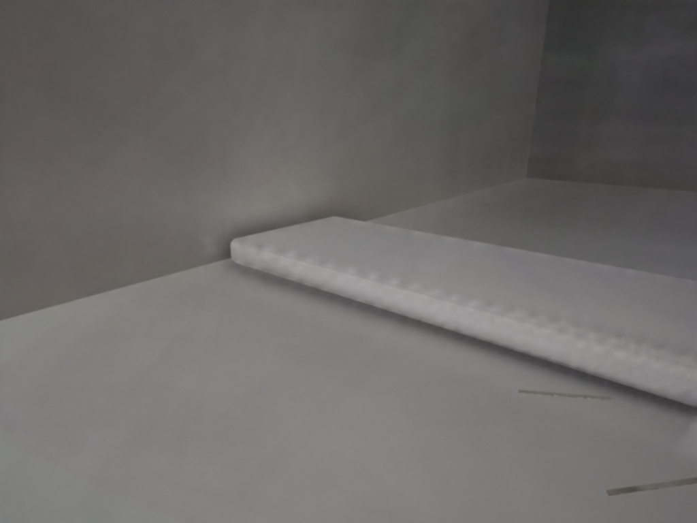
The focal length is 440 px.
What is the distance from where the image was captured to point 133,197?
115mm

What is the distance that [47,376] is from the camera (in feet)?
0.249

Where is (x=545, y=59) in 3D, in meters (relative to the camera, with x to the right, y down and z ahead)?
(0.160, -0.164, 0.359)

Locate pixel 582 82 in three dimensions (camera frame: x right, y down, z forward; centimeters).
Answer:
(18.4, -14.0, 34.7)

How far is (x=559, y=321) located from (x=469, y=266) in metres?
0.033

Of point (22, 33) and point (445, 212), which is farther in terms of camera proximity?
point (445, 212)

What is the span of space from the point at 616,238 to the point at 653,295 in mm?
98

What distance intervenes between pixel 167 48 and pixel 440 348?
0.101 m

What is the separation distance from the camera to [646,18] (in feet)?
1.035

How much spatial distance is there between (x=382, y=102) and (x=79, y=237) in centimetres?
13.5

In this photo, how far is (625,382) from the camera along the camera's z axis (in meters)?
0.074

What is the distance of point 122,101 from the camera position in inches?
4.25

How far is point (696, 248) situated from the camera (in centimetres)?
16.6

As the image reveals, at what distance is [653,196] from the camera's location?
293 mm

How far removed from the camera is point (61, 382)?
0.244 ft

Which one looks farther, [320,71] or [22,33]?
[320,71]

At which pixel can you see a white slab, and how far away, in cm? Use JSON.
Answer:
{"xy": [478, 280], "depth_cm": 10.1}
